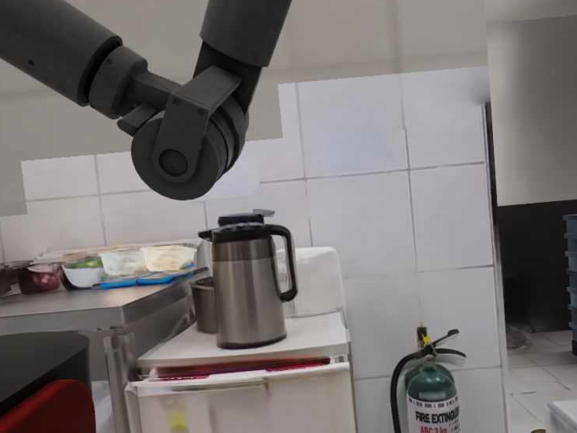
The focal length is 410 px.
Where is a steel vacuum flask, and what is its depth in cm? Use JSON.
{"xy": [253, 322], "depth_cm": 78.8}
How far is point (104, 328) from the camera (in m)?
0.698
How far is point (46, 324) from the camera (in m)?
0.699
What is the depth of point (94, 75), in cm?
36.4
